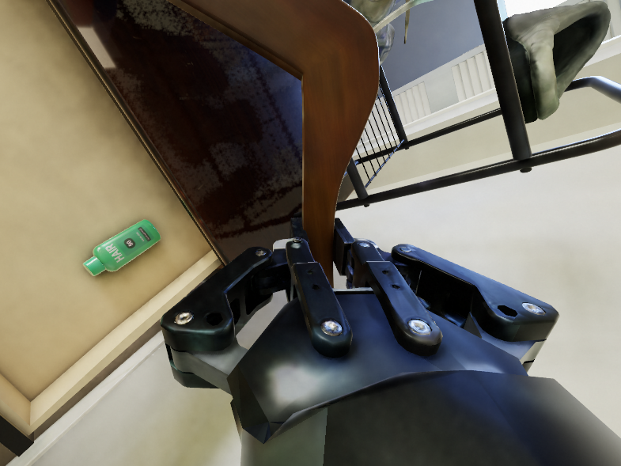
Input: Who is nearer to the camera, the point at (526, 59) or the brown wooden hanger seen at (320, 33)?
Output: brown wooden hanger seen at (320, 33)
Input: How far is the black metal shoe rack seen at (486, 15) away from the brown wooden hanger seen at (320, 33) in millimetres?
Output: 201
Input: Please report the distance between the lens and the black metal shoe rack seen at (486, 15). [millimetres]
Output: 242
Input: Please tell me the depth of the point at (464, 236) as seen from the camera. [millimetres]
Output: 756
Input: How much is the distance from the point at (194, 286) to the point at (169, 133) in millimetres?
Output: 215
Input: I need to know: is the point at (384, 172) nearer the camera than the point at (194, 286) is?
Output: no
Input: Give the 3D distance separating the point at (464, 236) and the point at (382, 52). [millimetres]
Output: 533
